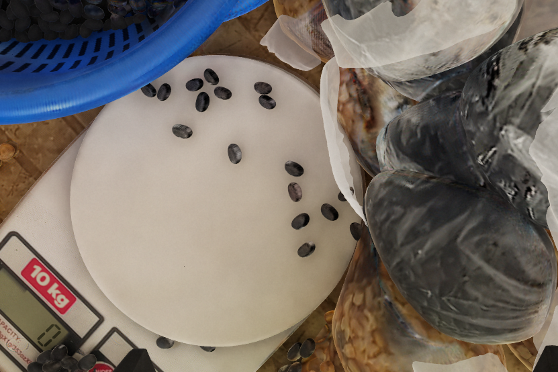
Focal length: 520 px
sideways offset of the point at x=478, y=121 from fingertips: 5.5 cm right.
forward reach from the fingertips to the point at x=213, y=108: 16.4 cm.
TCP lateral offset to the point at x=29, y=306: 16.9 cm left.
lateral correction for the point at x=213, y=108: Left.
forward end effector travel left to the point at x=29, y=306: 10.9 cm.
